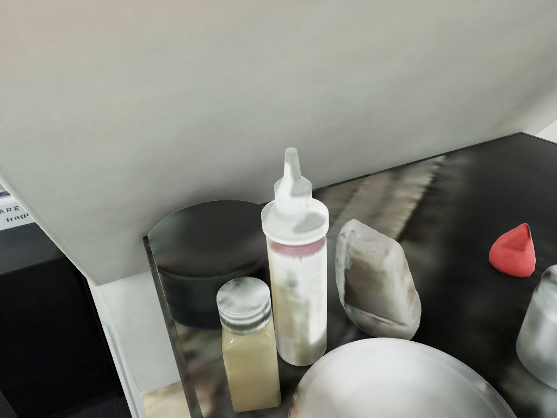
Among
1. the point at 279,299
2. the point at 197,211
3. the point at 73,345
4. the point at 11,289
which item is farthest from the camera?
the point at 73,345

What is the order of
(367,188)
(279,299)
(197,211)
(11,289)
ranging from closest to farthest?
(279,299)
(197,211)
(367,188)
(11,289)

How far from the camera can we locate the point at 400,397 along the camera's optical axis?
0.899ft

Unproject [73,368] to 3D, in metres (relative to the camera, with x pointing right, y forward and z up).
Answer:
(-0.843, 1.618, -0.653)

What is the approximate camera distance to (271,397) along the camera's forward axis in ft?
0.911

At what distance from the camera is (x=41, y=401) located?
1.620 m

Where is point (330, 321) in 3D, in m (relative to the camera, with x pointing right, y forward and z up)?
(0.046, 0.352, -0.101)

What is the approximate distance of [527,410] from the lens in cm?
27.2

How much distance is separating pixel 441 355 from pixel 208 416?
172 mm

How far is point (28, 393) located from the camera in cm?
157.6

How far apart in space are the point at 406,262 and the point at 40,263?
142.1cm

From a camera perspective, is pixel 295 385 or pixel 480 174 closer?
pixel 295 385

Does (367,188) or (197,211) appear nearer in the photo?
(197,211)

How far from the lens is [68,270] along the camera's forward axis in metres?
1.428

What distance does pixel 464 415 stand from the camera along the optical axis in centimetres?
25.8

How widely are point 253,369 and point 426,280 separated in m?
0.211

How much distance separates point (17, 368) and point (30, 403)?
0.201 metres

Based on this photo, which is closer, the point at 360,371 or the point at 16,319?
the point at 360,371

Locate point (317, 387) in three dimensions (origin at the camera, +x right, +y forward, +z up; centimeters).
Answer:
(2.7, 27.3, -12.3)

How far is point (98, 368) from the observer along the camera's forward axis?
167.6 centimetres

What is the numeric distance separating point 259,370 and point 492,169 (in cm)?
49.4

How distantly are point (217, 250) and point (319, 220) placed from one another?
0.420ft

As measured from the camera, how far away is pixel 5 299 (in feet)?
4.498
